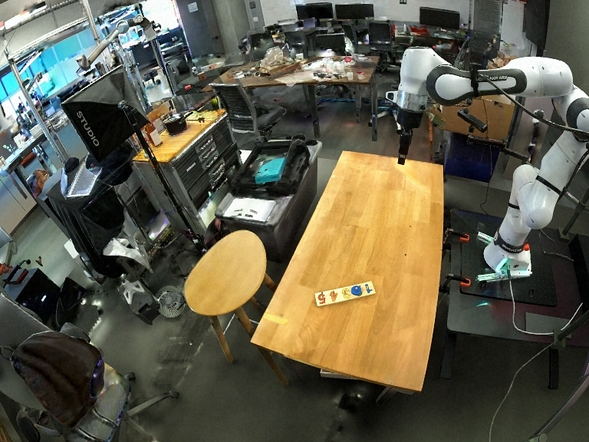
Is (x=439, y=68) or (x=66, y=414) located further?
(x=66, y=414)

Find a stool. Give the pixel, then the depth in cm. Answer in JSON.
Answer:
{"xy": [227, 272], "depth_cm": 111.6}

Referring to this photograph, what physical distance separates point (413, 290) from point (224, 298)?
707 mm

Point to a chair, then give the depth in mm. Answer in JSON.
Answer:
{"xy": [112, 401], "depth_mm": 954}

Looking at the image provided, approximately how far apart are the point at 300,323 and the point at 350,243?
400mm

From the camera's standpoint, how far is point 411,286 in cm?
97.3

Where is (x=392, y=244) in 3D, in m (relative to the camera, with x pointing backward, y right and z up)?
(-1.121, 0.404, -0.097)

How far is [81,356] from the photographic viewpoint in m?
0.890

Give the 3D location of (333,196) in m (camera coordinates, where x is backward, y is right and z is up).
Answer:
(-1.372, 0.193, 0.118)

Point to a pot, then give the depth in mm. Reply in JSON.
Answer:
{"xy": [171, 127], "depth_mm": 1823}

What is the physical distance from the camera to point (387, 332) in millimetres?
870

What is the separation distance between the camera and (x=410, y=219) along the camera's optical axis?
47.06 inches

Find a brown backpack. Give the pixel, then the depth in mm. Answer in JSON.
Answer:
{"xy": [48, 357], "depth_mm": 782}

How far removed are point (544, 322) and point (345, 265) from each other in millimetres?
853

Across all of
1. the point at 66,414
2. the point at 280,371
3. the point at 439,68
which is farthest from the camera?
the point at 280,371

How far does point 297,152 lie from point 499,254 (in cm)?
156.0

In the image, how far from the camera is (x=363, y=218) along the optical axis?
49.05 inches

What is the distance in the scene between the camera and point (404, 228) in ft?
3.833

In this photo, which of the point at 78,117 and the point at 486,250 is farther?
the point at 78,117

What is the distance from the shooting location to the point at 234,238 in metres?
1.204

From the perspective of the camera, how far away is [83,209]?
144.2 cm
